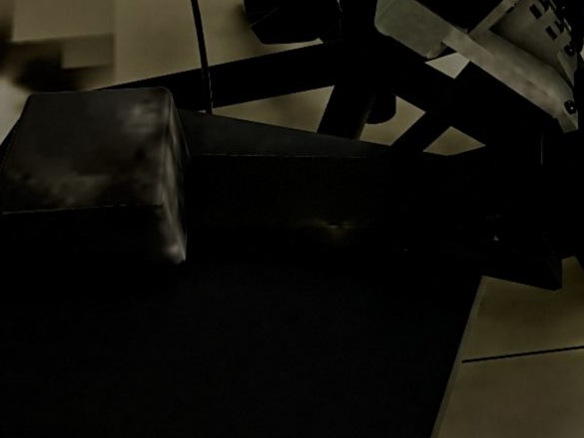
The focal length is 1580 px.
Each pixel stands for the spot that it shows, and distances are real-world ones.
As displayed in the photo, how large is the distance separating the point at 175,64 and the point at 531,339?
0.583 metres

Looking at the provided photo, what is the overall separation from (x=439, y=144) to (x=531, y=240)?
3.470 ft

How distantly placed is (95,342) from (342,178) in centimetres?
13.3

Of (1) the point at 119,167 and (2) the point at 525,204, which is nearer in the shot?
(2) the point at 525,204

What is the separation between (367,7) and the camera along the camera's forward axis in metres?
1.498

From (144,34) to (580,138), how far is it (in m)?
1.288

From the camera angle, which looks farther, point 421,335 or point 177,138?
point 177,138

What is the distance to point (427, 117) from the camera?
0.700 m

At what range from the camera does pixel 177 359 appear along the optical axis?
2.132 ft

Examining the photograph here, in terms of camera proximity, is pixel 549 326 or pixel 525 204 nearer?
pixel 525 204

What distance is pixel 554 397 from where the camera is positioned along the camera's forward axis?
1.416 m

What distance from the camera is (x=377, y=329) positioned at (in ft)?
2.167

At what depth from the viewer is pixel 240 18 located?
74.43 inches

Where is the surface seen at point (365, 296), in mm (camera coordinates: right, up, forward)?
(31, -33, 675)

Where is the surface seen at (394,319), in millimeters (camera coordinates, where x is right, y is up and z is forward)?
(43, -42, 664)

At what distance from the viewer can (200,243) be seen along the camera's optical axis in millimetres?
693

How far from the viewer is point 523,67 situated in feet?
2.048
